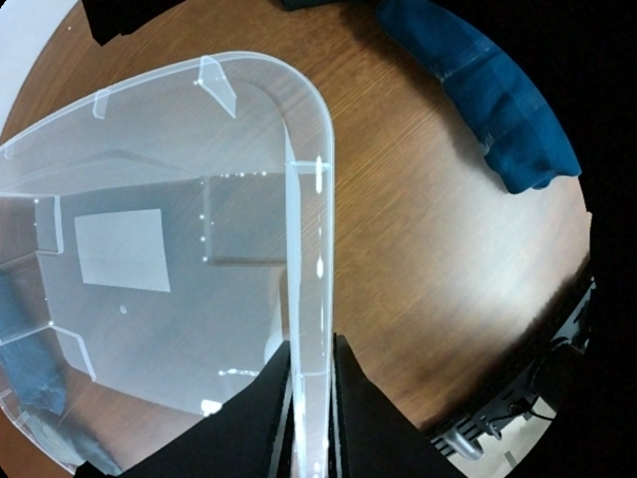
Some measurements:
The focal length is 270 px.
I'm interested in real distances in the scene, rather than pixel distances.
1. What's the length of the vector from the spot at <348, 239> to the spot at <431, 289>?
Approx. 8.3 centimetres.
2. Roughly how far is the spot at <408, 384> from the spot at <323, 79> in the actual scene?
Approx. 27.8 centimetres.
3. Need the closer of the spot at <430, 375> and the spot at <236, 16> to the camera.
The spot at <236, 16>.
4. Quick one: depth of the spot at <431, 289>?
Approx. 20.6 centimetres.
